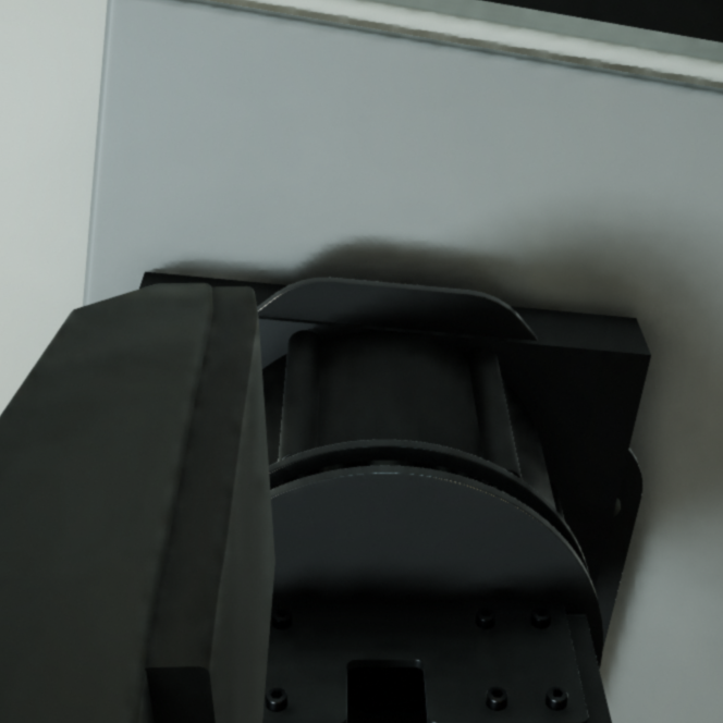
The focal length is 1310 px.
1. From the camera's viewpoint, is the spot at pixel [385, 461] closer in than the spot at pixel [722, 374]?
Yes.
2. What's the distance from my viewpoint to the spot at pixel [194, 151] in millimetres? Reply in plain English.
Its depth is about 335 mm.
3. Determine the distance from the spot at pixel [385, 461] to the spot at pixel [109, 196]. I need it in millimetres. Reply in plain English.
It comes to 111 mm.
